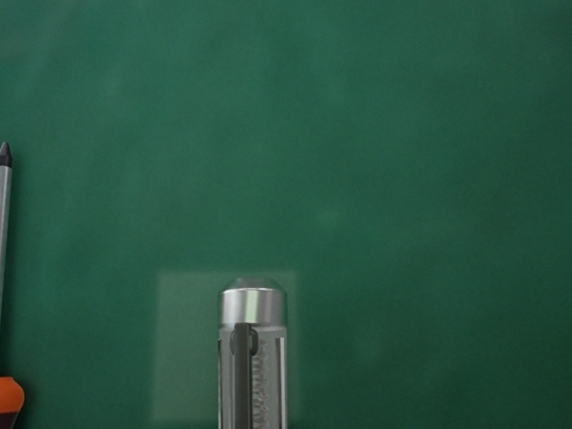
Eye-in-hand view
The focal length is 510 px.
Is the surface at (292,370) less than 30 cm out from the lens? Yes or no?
yes

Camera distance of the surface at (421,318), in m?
0.160 m

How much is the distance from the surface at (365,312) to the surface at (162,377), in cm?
6.4 cm

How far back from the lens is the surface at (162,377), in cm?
15.0 cm

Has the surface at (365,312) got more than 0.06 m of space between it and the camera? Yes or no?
yes

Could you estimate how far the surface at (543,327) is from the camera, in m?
0.162 m

